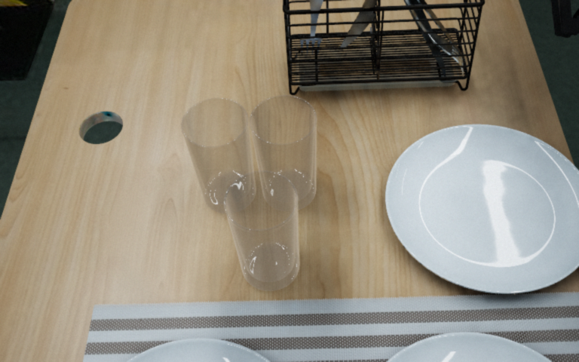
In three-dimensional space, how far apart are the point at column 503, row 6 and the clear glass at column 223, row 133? About 43.0 cm
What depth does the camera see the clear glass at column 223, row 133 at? About 65.6 cm
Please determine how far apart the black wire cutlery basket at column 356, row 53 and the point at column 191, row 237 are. About 30.5 cm
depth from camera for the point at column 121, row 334 About 59.8 cm
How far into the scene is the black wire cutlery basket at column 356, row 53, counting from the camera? About 79.4 cm
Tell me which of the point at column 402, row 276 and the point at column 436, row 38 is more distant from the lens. The point at column 436, row 38
